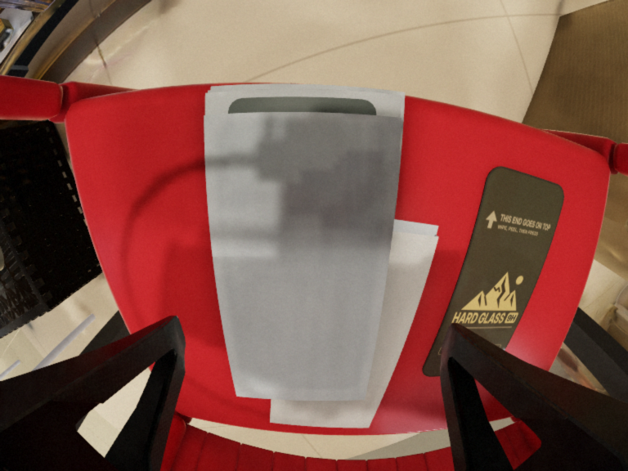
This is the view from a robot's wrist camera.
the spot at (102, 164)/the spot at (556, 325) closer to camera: the spot at (102, 164)
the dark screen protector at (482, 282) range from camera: 16cm
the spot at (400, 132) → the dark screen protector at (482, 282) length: 10cm
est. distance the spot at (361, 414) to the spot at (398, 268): 12cm
